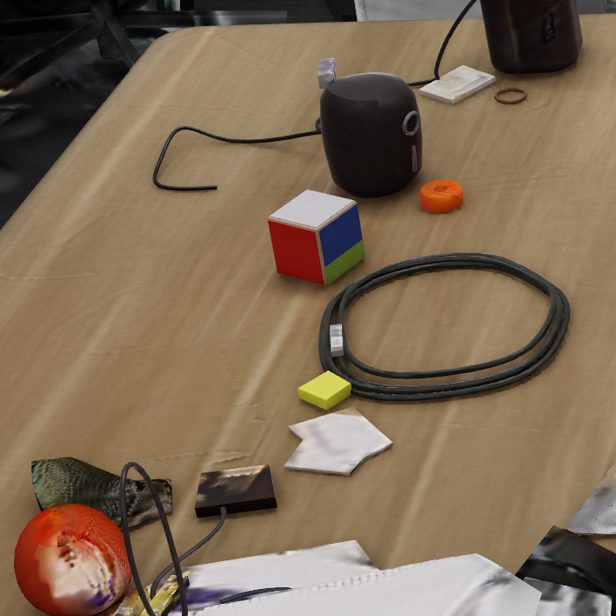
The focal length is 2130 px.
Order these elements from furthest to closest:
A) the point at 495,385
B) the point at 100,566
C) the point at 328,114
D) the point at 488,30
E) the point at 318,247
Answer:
the point at 488,30 → the point at 328,114 → the point at 318,247 → the point at 495,385 → the point at 100,566

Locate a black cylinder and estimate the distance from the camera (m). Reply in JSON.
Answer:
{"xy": [539, 38], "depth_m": 2.068}

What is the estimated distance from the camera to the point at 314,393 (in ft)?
5.341

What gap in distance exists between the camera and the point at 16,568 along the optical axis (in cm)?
142.9

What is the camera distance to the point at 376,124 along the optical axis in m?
1.867

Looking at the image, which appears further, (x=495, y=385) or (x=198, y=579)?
(x=495, y=385)

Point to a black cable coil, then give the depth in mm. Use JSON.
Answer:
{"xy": [349, 291], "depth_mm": 1756}

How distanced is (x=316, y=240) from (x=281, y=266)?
0.057m

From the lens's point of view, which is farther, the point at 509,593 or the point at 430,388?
the point at 430,388

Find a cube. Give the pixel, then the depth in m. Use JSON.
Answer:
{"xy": [331, 237], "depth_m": 1.777}

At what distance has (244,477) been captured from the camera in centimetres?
154.6

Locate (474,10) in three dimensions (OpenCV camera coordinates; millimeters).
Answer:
(250, -446, 3199)

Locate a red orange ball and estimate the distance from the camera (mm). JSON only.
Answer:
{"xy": [74, 545], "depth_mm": 1411}

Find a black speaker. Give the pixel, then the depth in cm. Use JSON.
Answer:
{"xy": [367, 135], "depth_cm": 187.0}

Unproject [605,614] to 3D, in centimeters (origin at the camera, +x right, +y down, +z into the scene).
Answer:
(18.2, 18.8, 130.7)

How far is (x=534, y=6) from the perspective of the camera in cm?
205.2

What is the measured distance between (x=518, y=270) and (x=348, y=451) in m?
0.268

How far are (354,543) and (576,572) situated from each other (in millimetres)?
176

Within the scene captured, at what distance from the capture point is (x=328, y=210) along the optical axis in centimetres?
178.7

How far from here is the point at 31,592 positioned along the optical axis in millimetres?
1421

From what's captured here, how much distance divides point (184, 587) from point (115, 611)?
50 millimetres

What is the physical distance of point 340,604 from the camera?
1.349 m

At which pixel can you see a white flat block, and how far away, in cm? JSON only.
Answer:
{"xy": [458, 83], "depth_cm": 208.7}
